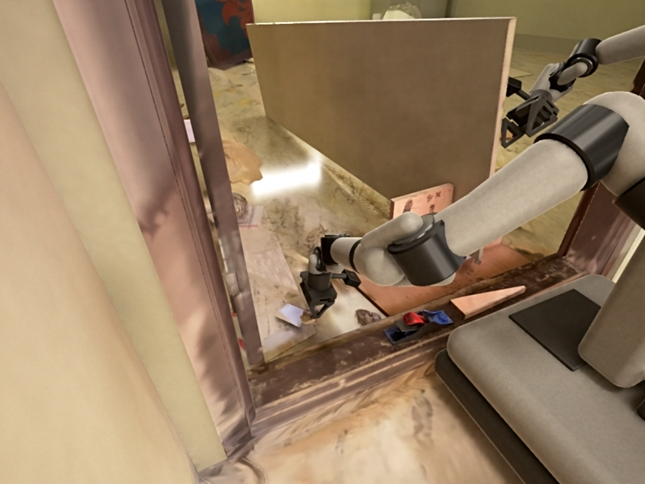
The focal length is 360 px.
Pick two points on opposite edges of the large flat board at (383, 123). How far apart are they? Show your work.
Real size ≈ 59.3 cm
Opposite edges: (381, 20), (385, 197)
Size in pixels = √((385 - 381)² + (197 - 20)²) = 177 px
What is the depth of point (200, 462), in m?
0.698
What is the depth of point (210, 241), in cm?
46.5
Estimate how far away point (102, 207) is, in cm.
37.9
